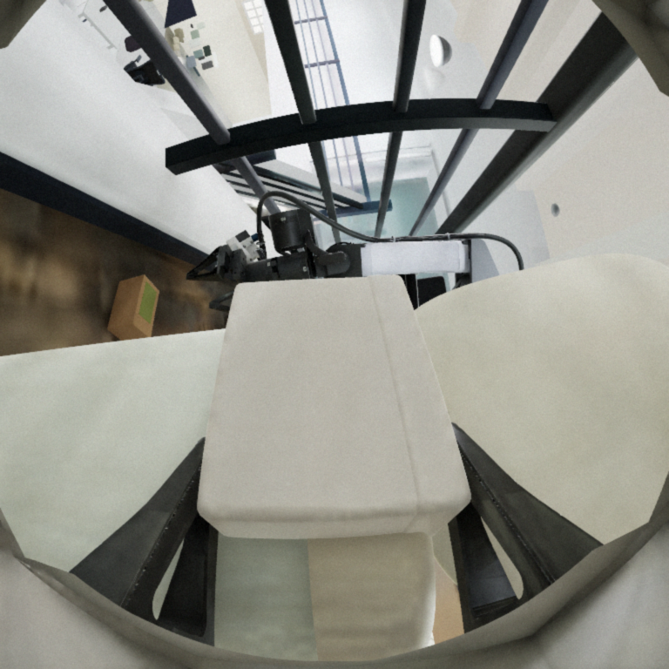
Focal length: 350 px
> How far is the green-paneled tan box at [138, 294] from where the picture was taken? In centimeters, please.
57.2 centimeters
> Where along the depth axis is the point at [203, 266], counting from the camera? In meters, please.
0.546 meters
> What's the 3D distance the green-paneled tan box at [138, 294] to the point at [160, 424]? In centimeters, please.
54.4 centimeters
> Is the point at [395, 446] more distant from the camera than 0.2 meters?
nope
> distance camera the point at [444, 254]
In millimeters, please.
539 millimeters
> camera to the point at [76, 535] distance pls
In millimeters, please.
92 millimeters
